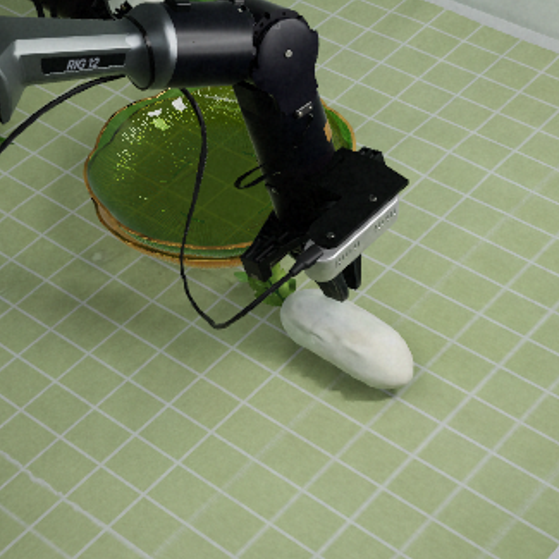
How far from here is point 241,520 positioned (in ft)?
3.595

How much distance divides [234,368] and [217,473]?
110mm

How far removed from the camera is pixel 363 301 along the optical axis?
1.252 metres

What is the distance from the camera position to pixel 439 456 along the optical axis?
3.697 feet

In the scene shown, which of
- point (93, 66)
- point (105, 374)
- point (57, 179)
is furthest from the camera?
point (57, 179)

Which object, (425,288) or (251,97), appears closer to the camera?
(251,97)

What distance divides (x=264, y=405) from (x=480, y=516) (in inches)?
7.96

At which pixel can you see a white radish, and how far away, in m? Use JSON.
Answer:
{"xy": [332, 320], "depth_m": 1.166}

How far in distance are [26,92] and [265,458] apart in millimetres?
559

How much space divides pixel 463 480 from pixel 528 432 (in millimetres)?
71

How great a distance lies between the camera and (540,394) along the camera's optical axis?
3.823ft

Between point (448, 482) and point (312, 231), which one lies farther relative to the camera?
point (448, 482)

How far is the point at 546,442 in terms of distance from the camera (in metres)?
1.130

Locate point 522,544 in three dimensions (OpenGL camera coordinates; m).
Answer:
(0.178, -0.195, -1.064)

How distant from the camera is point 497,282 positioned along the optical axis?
125.9cm

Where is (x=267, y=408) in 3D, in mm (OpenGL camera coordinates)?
(-10, -105, -1173)

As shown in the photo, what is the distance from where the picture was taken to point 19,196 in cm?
138.2

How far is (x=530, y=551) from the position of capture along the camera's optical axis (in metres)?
1.060
